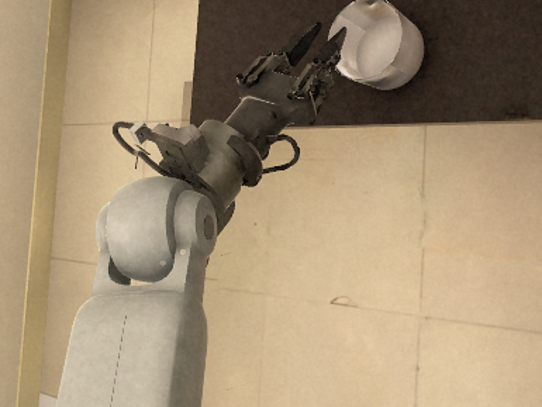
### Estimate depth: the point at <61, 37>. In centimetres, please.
It's 218 centimeters away.

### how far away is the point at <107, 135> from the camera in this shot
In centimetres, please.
Estimated at 207 centimeters.

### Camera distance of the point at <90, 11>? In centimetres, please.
Estimated at 215 centimeters.

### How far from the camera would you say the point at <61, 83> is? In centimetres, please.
It's about 219 centimeters away.

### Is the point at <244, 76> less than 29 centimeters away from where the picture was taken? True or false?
False

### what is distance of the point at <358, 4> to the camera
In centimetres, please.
68 centimeters or so.

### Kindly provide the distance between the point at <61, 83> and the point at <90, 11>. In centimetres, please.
Roughly 26 centimeters.

